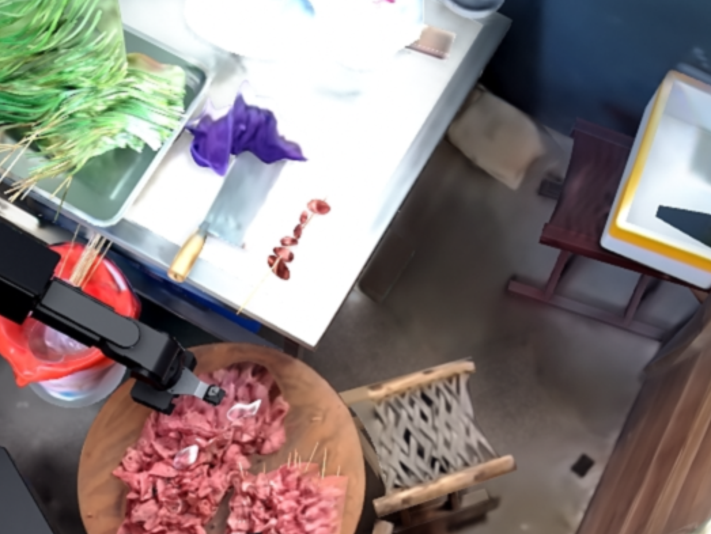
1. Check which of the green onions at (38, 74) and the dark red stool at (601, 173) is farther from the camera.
the dark red stool
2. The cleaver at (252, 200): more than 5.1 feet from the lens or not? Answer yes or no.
yes
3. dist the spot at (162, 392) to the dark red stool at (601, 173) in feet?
approximately 3 feet
